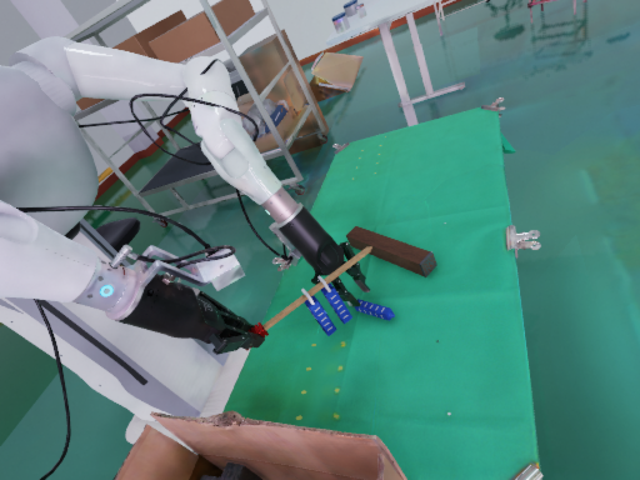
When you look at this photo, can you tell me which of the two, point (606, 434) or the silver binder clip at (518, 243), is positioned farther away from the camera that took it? Point (606, 434).
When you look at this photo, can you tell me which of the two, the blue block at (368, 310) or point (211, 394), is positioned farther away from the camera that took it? Point (211, 394).
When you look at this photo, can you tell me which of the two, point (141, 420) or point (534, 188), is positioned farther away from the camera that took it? Point (534, 188).
